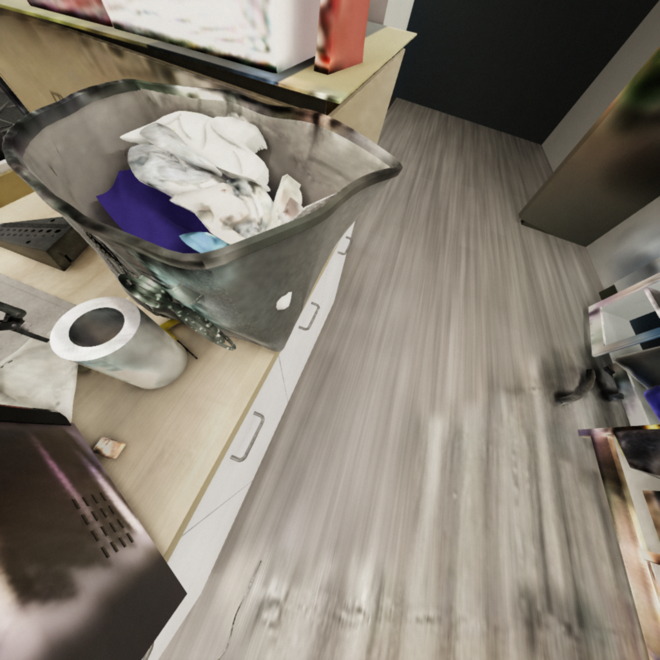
how far away is the red box at (331,37) from the camera in this shot
[cm]
=> 30 cm
Compare the depth of the grey cylinder at (109,331) and the white crumpled cloth at (183,153). Which is farther?
=> The grey cylinder
Out of point (116,267) and point (46,291), which one is the farther away?
=> Point (46,291)
What is the depth value of the off-white crumpled cloth at (229,208) in cm?
=> 32 cm
Quick one: depth of point (513,517) in cm?
=> 114 cm
How far is point (177,2) from me, looking through this camera in cm?
=> 29 cm
